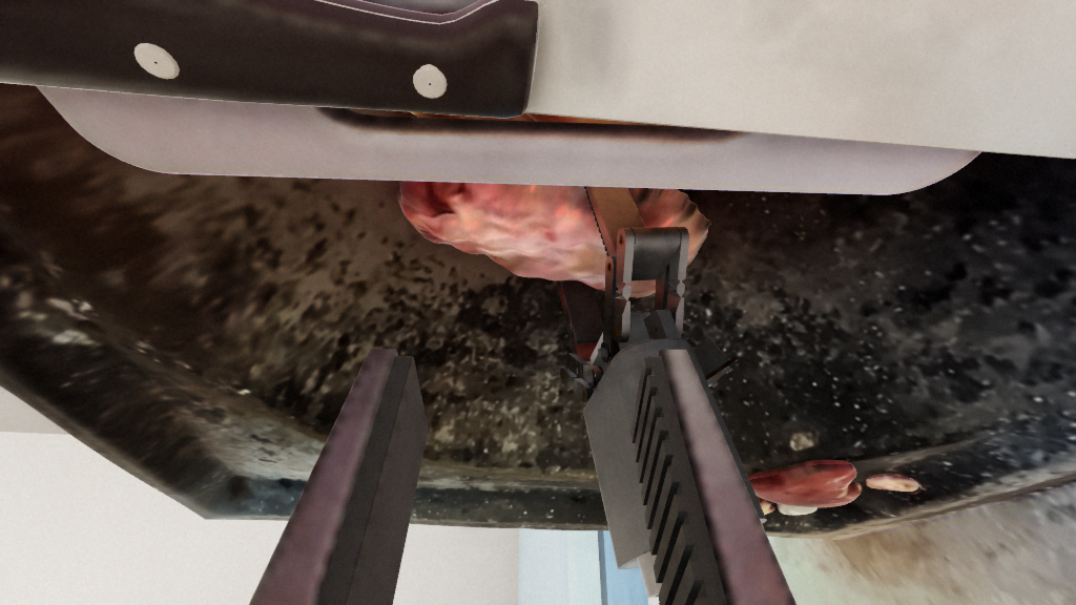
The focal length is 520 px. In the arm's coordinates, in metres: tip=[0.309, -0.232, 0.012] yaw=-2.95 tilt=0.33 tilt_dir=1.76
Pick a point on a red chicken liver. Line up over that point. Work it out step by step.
Red chicken liver: at (807, 483)
Spot straight below the gripper: (531, 172)
Error right in the picture ≈ 0.171 m
Error up in the picture ≈ -0.248 m
Picture right, in the arm's axes = (cos(yaw), sin(yaw)) = (cos(-2.95), sin(-2.95)) = (-0.982, -0.190)
Picture up, in the arm's axes = (-sin(yaw), cos(yaw)) = (0.190, -0.982)
Move = error right × picture right + error up × picture up = 0.171 × (-0.982, -0.190) + (-0.248) × (0.190, -0.982) = (-0.215, 0.211) m
New position = tip + move = (0.309, -0.232) + (-0.215, 0.211) = (0.094, -0.021) m
Length of the move = √((-0.215)² + 0.211²) = 0.301 m
Lined up to begin with (within 0.02 m)? 0.301 ≥ 0.02, so no
